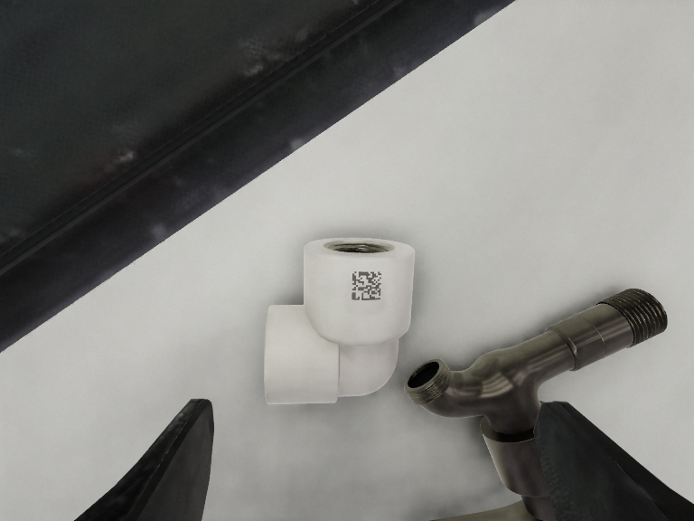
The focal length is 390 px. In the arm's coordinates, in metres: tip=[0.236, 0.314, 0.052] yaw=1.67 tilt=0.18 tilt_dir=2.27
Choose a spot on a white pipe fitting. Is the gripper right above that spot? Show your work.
White pipe fitting: at (342, 326)
Going straight down, the gripper lands at: (362, 393)
Gap right in the picture: about -0.008 m
Gap up in the picture: about 0.026 m
Picture right, in the arm's axes = (cos(yaw), sin(yaw)) = (cos(1.67), sin(1.67)) = (-0.099, 0.995)
Picture up, in the arm's axes = (-sin(yaw), cos(yaw)) = (-0.995, -0.099)
Move = gap right * picture right + gap up * picture up = -0.008 * (-0.099, 0.995) + 0.026 * (-0.995, -0.099) = (-0.025, -0.011) m
New position = tip + move = (0.236, 0.314) + (-0.025, -0.011) = (0.211, 0.303) m
Length of the move = sqrt((-0.025)^2 + (-0.011)^2) = 0.027 m
Lined up (within 0.02 m)? 0.027 >= 0.02, so no
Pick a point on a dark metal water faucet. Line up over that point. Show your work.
Dark metal water faucet: at (501, 388)
Going straight down, the gripper lands at: (362, 393)
Gap right in the picture: about 0.054 m
Gap up in the picture: about -0.005 m
Picture right, in the arm's axes = (cos(yaw), sin(yaw)) = (cos(1.67), sin(1.67)) = (-0.099, 0.995)
Picture up, in the arm's axes = (-sin(yaw), cos(yaw)) = (-0.995, -0.099)
Move = gap right * picture right + gap up * picture up = 0.054 * (-0.099, 0.995) + (-0.005) * (-0.995, -0.099) = (0.000, 0.054) m
New position = tip + move = (0.236, 0.314) + (0.000, 0.054) = (0.236, 0.368) m
Length of the move = sqrt(0.000^2 + 0.054^2) = 0.054 m
Lined up to begin with (within 0.02 m)? 0.054 >= 0.02, so no
